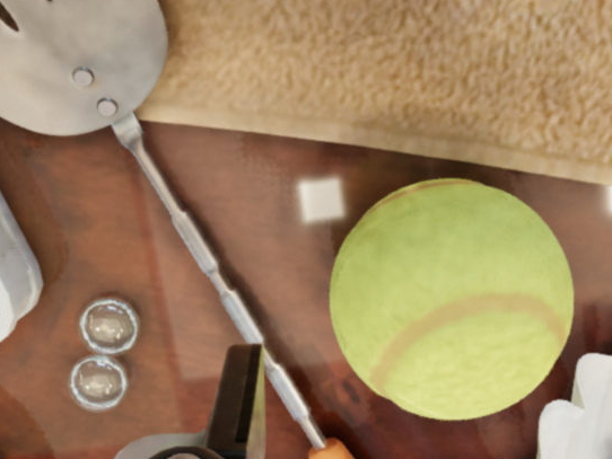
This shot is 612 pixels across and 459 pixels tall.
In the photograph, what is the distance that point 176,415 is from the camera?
28.2 cm

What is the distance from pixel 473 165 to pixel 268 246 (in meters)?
0.066

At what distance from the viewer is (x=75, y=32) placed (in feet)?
0.760

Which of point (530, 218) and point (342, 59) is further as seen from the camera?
point (342, 59)

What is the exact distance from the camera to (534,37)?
0.773 ft

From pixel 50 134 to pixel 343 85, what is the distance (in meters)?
0.086

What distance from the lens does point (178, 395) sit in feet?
0.920

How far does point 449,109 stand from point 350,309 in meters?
0.068

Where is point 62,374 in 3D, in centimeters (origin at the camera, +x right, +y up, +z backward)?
(-7.8, -4.7, -28.0)

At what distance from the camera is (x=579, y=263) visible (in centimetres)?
26.3

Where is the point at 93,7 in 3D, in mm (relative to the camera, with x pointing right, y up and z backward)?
(-56, 58, -227)

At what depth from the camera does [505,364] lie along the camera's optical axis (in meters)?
0.206

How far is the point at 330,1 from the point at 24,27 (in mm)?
82

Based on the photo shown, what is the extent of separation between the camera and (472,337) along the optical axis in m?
0.202

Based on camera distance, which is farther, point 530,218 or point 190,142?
point 190,142

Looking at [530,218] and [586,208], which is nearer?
[530,218]

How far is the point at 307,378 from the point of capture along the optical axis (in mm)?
277
